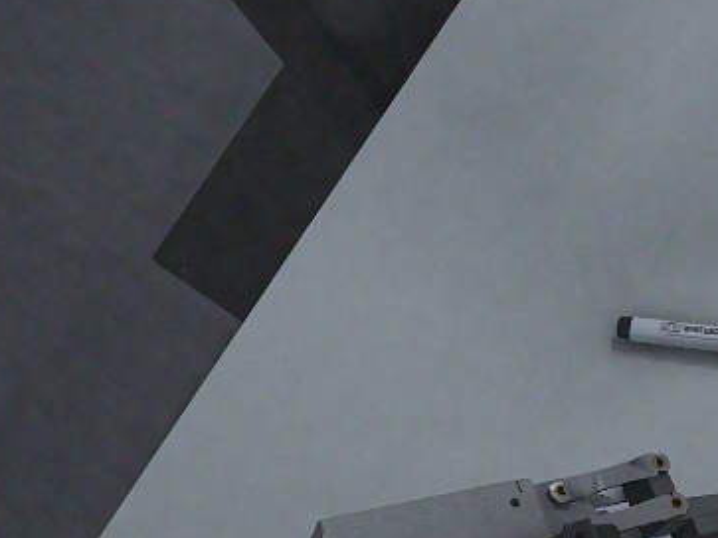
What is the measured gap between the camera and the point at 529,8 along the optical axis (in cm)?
78.9

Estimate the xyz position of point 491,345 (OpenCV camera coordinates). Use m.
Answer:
(0.089, 0.052, 0.698)

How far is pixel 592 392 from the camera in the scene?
65.9 centimetres

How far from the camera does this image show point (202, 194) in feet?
4.491

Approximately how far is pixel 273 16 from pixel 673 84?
0.313 metres

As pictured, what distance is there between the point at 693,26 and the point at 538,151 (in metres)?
0.129

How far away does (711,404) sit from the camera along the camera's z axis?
628 millimetres

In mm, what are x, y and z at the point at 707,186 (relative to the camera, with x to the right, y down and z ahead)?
(223, -51, 682)

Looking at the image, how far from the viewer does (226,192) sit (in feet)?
4.443

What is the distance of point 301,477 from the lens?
0.715m

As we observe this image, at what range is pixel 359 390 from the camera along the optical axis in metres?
0.724

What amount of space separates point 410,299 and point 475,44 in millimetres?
203

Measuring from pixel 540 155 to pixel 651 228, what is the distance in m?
0.098

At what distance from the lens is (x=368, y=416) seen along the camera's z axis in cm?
71.3

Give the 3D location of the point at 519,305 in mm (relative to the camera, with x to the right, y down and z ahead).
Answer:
(107, 26, 701)

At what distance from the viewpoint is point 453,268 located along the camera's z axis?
28.80 inches
